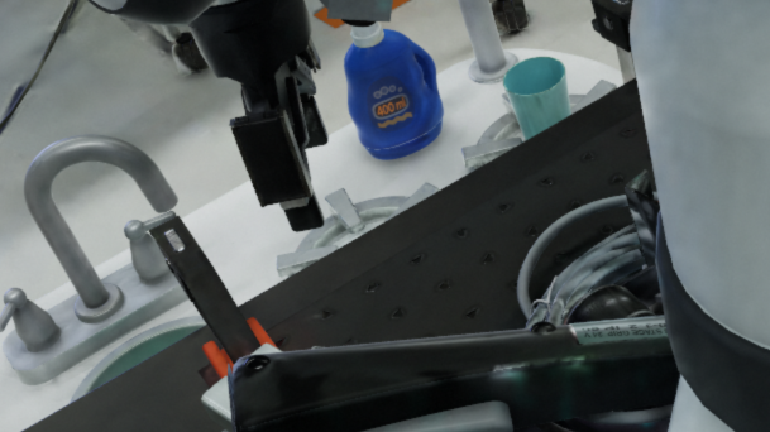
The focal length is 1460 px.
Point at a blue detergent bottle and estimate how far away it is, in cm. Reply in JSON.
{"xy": [378, 72], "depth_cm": 114.1}
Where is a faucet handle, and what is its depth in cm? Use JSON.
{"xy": [32, 327], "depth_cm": 108.6}
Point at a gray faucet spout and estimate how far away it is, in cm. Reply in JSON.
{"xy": [162, 191], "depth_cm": 105.2}
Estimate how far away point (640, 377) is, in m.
0.544
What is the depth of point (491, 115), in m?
1.215
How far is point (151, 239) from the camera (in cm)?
111.3
